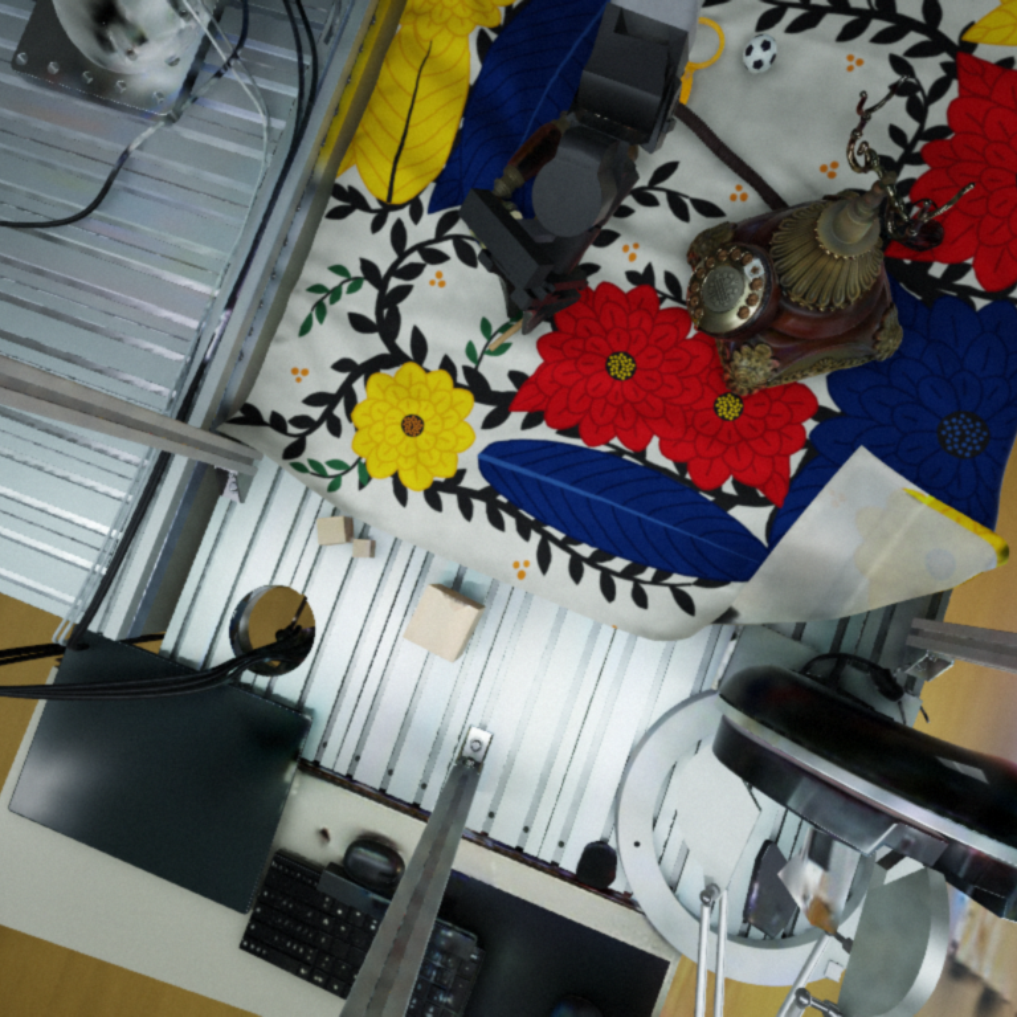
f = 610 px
The real width of the large wooden block located at (446, 623) is roughly 66 millimetres.
